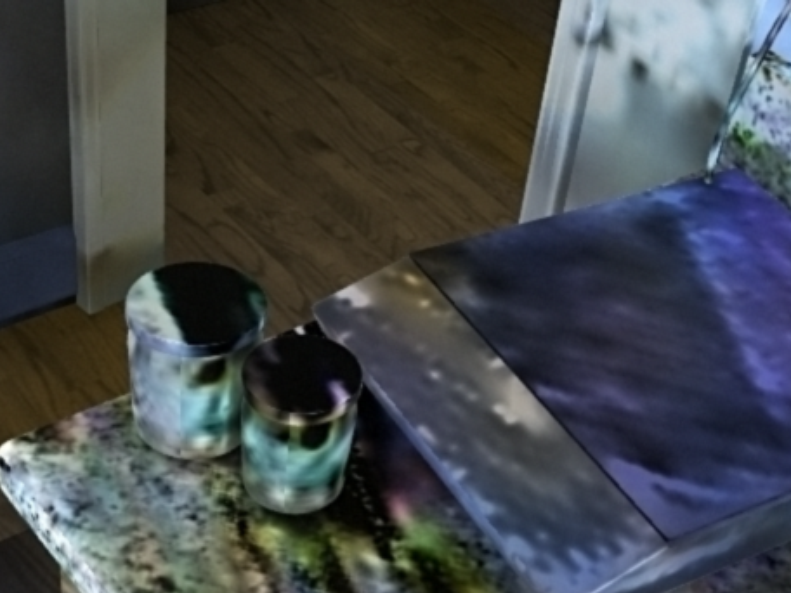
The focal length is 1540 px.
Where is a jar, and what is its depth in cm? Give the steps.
Position in the image: (198, 321)
Endpoints: (196, 262), (196, 459)
Size in pixels = 459 - 262 = 197 px
Physical size: about 11.9 cm
Distance = focal length * physical size / size in pixels = 1540 * 11.9 / 197 = 93.0 cm
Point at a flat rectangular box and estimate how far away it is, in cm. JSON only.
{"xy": [614, 394], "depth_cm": 94.2}
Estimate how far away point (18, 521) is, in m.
2.108
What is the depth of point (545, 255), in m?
1.042
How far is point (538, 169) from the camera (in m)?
1.443
